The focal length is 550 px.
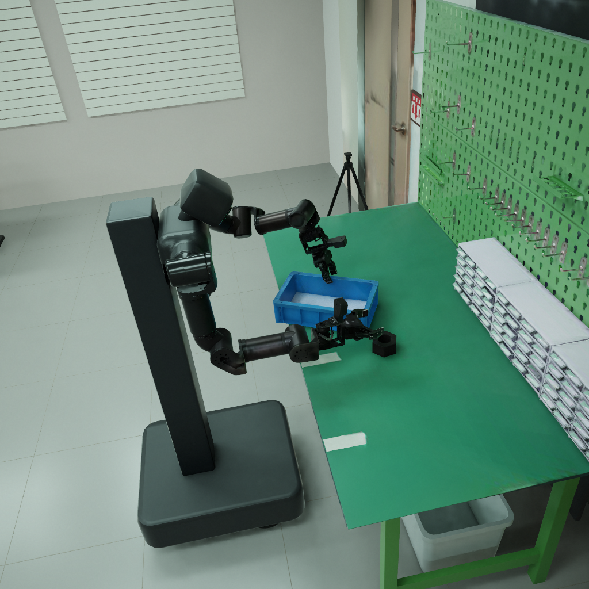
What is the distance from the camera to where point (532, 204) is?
1.910 m

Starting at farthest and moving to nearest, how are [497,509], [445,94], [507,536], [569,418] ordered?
1. [445,94]
2. [507,536]
3. [497,509]
4. [569,418]

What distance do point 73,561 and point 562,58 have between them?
264.5 centimetres

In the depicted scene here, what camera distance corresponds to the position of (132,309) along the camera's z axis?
1862mm

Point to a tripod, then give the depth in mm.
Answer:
(348,163), 3322 mm

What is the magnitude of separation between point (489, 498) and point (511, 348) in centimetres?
70.4

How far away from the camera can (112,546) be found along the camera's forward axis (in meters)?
2.408

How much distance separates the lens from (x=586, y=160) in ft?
5.240

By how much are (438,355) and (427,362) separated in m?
0.056

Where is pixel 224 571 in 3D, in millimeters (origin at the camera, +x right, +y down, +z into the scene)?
(-289, 1147, 2276)

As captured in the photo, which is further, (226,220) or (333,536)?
(333,536)

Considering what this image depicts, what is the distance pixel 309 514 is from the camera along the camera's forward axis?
96.87 inches

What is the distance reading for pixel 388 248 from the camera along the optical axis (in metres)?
2.654

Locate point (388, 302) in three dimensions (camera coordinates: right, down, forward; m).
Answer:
(0.393, 0.032, 2.294)

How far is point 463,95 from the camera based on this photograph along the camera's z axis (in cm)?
228.1

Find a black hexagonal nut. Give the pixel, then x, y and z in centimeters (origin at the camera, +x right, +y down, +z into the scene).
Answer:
(388, 341), at (35.2, 17.8, 205.7)

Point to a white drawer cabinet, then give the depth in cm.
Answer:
(513,330), 187.7 cm

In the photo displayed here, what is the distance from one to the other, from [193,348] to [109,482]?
3.358 feet

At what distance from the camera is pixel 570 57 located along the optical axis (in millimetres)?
1590

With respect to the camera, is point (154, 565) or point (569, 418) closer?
point (569, 418)
